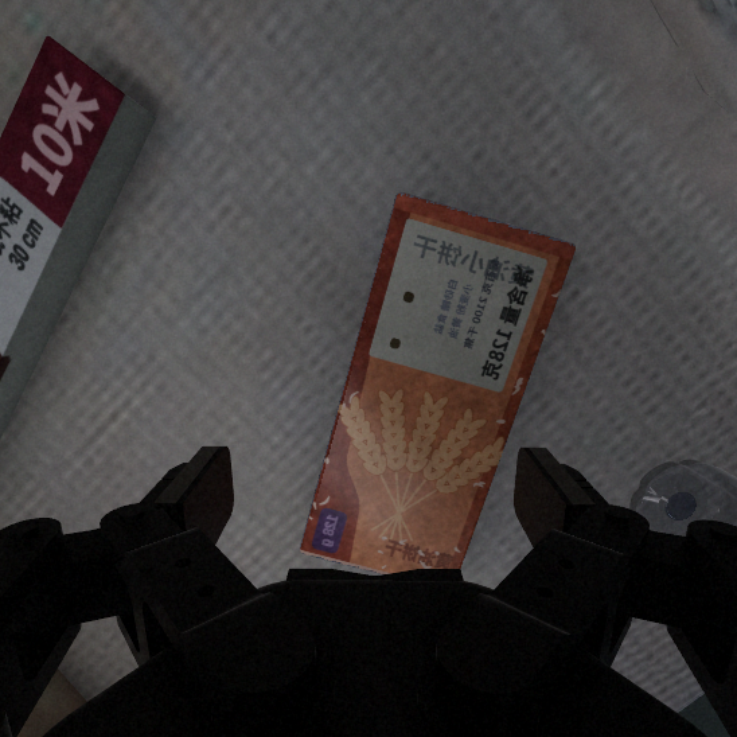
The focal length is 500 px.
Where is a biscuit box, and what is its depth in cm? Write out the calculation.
Location: (405, 410)
Opposite edges: (347, 371), (515, 417)
Apparent size = sqrt((515 - 347)^2 + (417 - 371)^2) = 174 px
True size: about 9.2 cm
Depth = focal length * true size / apparent size = 500 * 9.2 / 174 = 26.4 cm
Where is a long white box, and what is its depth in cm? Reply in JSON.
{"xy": [75, 167], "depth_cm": 24.6}
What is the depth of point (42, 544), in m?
0.094
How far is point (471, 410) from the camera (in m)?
0.261
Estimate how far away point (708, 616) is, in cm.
9.7
